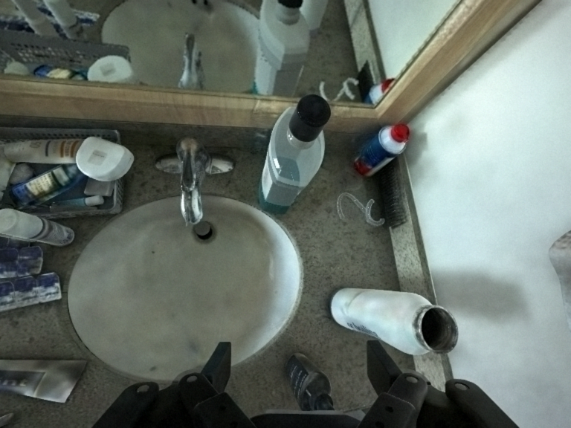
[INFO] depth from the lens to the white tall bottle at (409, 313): 28.4 cm
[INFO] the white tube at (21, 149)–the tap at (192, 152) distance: 28.9 cm
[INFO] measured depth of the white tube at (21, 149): 42.3 cm
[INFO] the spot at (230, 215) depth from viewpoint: 63.9 cm
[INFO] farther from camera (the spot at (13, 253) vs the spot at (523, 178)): The spot at (13, 253)
